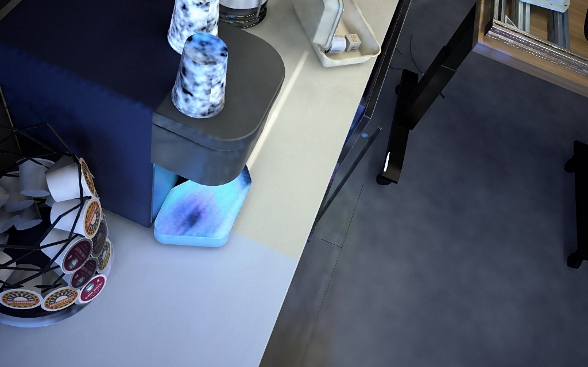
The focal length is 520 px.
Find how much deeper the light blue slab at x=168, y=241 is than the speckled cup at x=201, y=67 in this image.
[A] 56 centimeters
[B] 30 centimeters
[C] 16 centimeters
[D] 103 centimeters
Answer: [B] 30 centimeters
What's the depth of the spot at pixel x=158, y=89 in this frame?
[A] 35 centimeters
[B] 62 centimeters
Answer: [B] 62 centimeters
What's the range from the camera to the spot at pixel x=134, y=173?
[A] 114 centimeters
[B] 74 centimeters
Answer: [B] 74 centimeters
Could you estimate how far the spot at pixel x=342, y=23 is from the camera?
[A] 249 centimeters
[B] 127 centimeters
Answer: [B] 127 centimeters
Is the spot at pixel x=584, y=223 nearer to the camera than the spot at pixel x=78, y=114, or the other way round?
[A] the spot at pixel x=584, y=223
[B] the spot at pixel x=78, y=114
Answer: [B] the spot at pixel x=78, y=114
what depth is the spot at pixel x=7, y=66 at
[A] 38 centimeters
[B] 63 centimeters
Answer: [B] 63 centimeters
